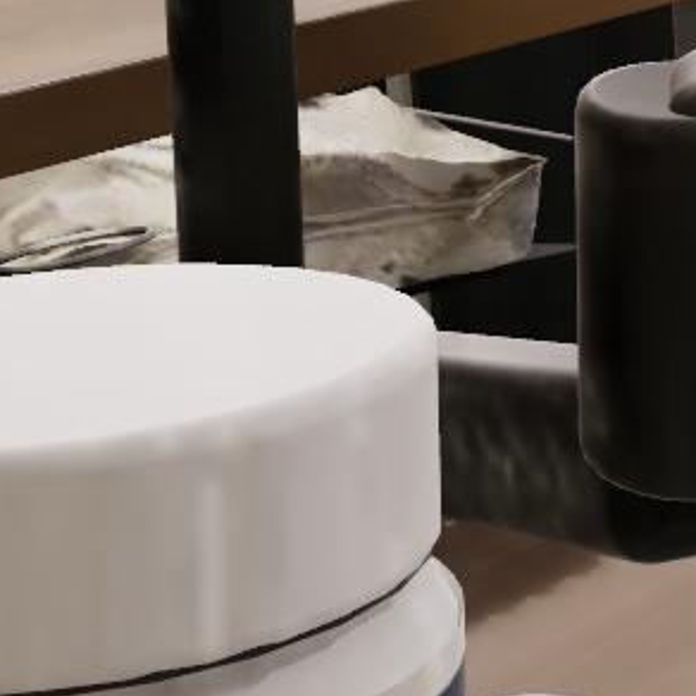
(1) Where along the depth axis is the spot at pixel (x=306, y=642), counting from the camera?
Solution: Its depth is about 14.0 in.
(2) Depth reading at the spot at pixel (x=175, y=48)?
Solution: It's 32.3 in away.
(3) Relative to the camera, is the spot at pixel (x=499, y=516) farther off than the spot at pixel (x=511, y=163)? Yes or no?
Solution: no
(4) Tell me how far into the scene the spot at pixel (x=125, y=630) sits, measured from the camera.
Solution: Roughly 13.3 in.
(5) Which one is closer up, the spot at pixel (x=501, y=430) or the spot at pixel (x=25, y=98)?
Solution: The spot at pixel (x=501, y=430) is nearer the lens.
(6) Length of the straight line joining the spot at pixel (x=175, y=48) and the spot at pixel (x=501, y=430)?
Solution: Approximately 7.7 in.
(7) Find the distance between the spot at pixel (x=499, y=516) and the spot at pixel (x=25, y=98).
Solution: Looks like 9.7 in.
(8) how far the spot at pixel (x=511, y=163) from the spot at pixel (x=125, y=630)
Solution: Just about 90.0 in.
